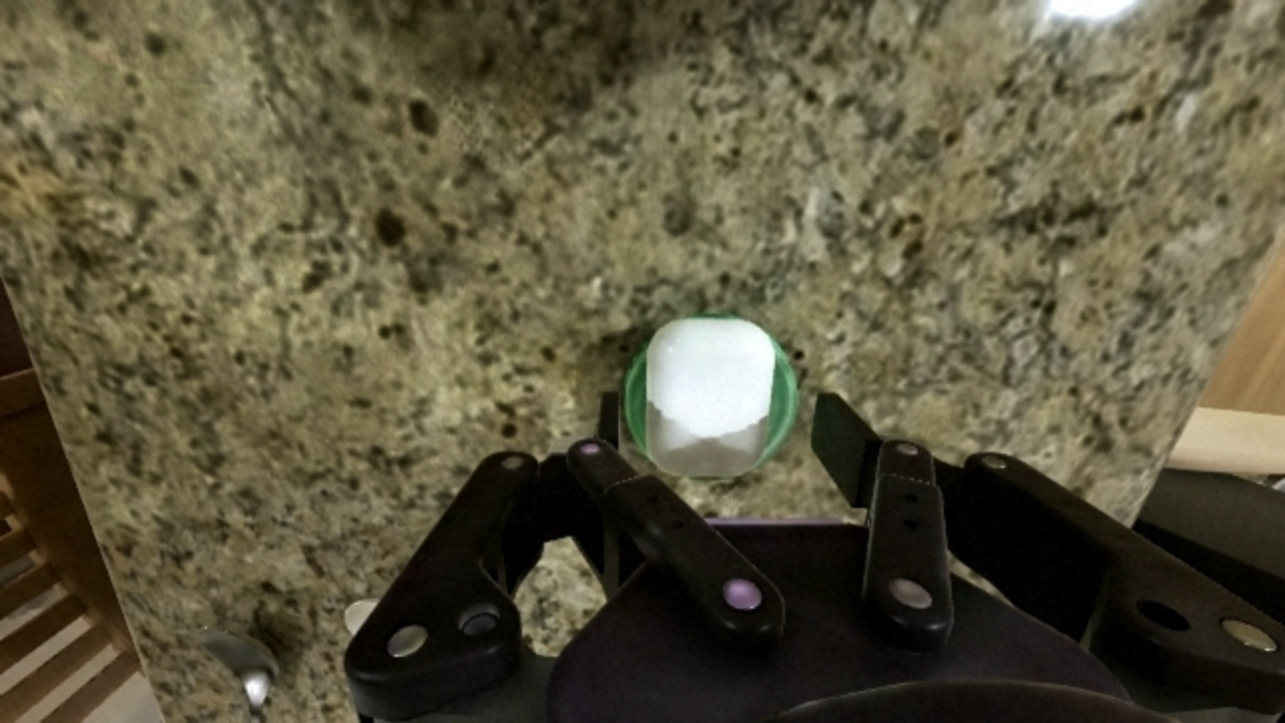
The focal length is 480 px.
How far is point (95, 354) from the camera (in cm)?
19.4
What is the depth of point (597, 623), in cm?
7.5
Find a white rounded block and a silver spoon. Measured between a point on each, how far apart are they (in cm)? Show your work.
White rounded block: at (719, 408), depth ≈ 16.2 cm
Silver spoon: at (235, 659), depth ≈ 24.6 cm
Gap across the image ≈ 27.4 cm
Depth gap = 24.6 - 16.2 = 8.4 cm
Straight-line distance = sqrt(gap across the image^2 + depth gap^2) = sqrt(27.4^2 + 8.4^2) = 28.7 cm
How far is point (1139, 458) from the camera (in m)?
0.21
